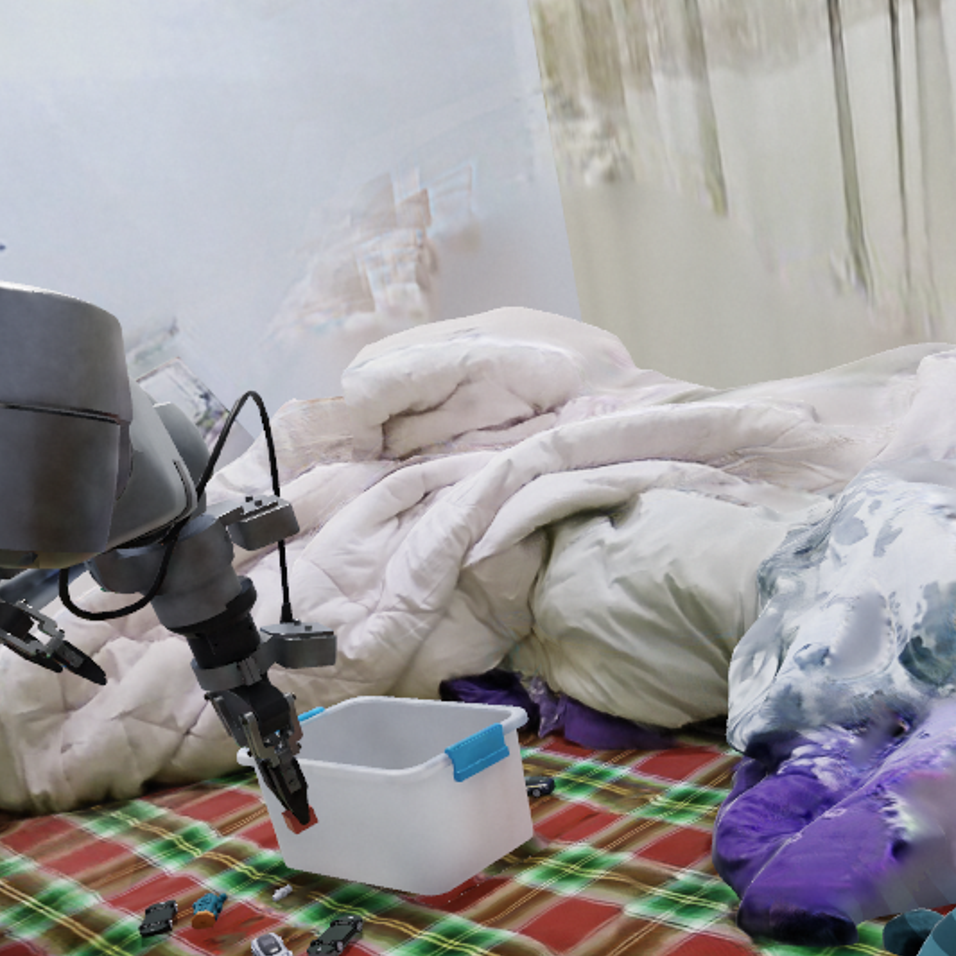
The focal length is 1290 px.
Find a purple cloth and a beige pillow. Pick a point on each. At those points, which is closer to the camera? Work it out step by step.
Purple cloth: at (870, 842), depth ~ 103.2 cm
Beige pillow: at (651, 635), depth ~ 141.3 cm
Comparison: 103.2 < 141.3
Closer: purple cloth
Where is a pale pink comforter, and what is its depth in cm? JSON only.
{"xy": [417, 494], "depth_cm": 165.5}
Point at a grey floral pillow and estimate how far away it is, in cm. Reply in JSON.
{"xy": [888, 628], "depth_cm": 124.2}
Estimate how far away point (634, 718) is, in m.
1.462
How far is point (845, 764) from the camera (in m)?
1.167
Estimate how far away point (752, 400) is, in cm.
153.1
